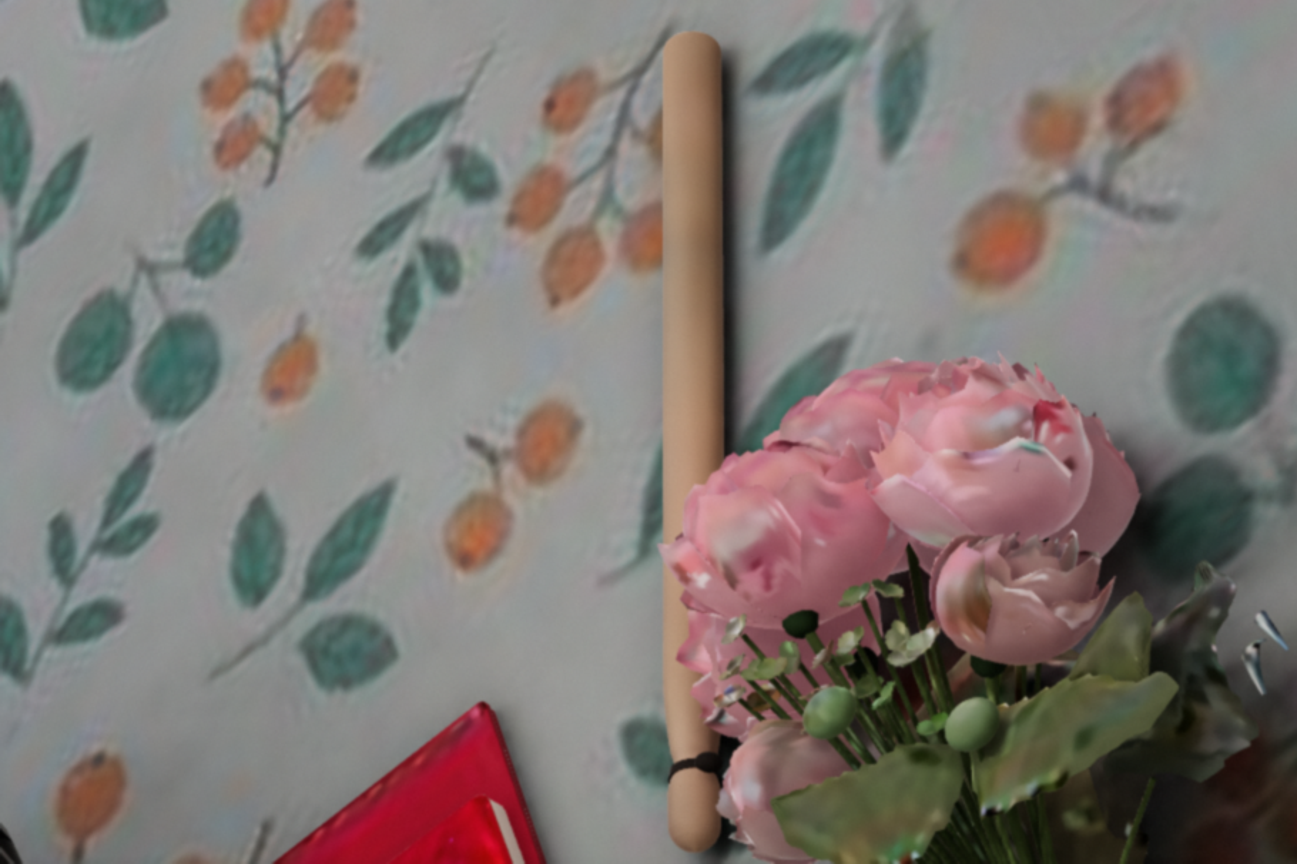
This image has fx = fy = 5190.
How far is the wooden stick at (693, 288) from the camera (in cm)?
131.9
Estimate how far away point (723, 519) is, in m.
1.181
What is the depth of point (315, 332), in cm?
142.4
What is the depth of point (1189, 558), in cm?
120.3
